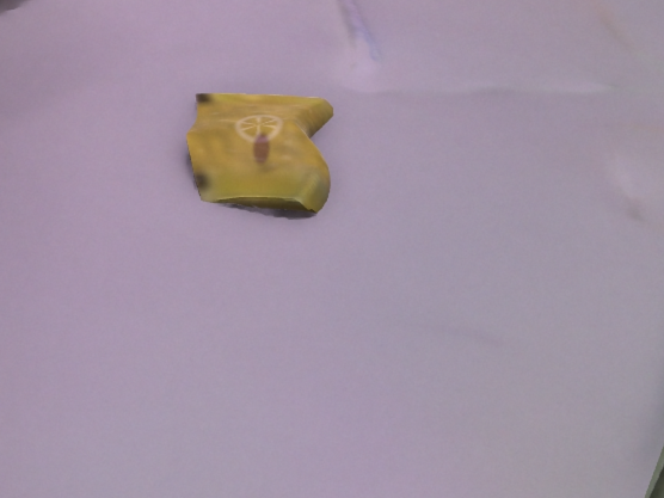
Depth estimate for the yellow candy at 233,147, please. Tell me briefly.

That's 10.4 inches.

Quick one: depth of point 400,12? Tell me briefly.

Looks like 14.8 inches.

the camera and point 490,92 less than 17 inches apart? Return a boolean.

True

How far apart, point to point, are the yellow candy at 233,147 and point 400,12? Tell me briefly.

They're about 5.5 inches apart.

